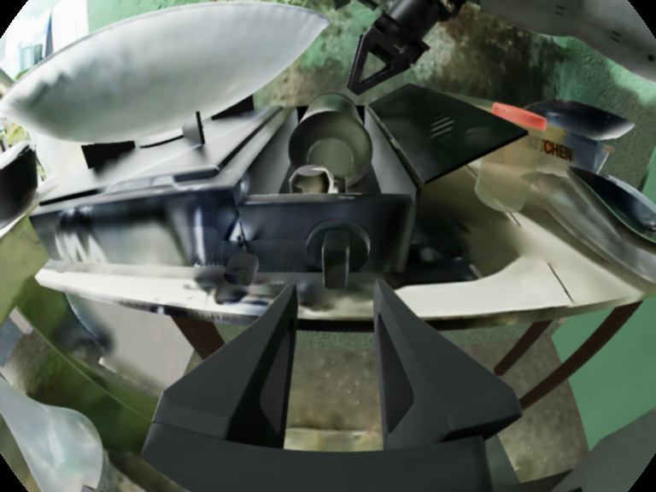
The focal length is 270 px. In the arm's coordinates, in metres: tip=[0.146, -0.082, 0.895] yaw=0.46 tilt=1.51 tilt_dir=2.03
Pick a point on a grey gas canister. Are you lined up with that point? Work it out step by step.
Grey gas canister: pixel (347, 143)
Going straight down, the gripper lands at: (335, 464)
Gap right in the image ≈ 0.009 m
Gap up in the image ≈ 0.112 m
Image right, in the arm's axes = (cos(yaw), sin(yaw)) = (cos(0.46), sin(0.46)) = (0.896, 0.444)
Image up, in the arm's axes = (-sin(yaw), cos(yaw)) = (-0.444, 0.896)
Move = gap right * image right + gap up * image up = 0.009 * (0.896, 0.444) + 0.112 * (-0.444, 0.896) = (-0.042, 0.104) m
New position = tip + move = (0.146, -0.082) + (-0.042, 0.104) = (0.104, 0.022) m
Length of the move = sqrt((-0.042)^2 + 0.104^2) = 0.112 m
Lined up (within 0.02 m)? 0.112 >= 0.02, so no
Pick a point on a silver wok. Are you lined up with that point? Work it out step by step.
Silver wok: pixel (215, 42)
Going straight down, the gripper lands at: (335, 464)
Gap right in the image ≈ -0.063 m
Gap up in the image ≈ 0.071 m
Image right, in the arm's axes = (cos(yaw), sin(yaw)) = (cos(0.46), sin(0.46)) = (0.896, 0.444)
Image up, in the arm's axes = (-sin(yaw), cos(yaw)) = (-0.444, 0.896)
Move = gap right * image right + gap up * image up = -0.063 * (0.896, 0.444) + 0.071 * (-0.444, 0.896) = (-0.088, 0.036) m
New position = tip + move = (0.146, -0.082) + (-0.088, 0.036) = (0.058, -0.046) m
Length of the move = sqrt((-0.088)^2 + 0.036^2) = 0.095 m
Lined up (within 0.02 m)? 0.095 >= 0.02, so no
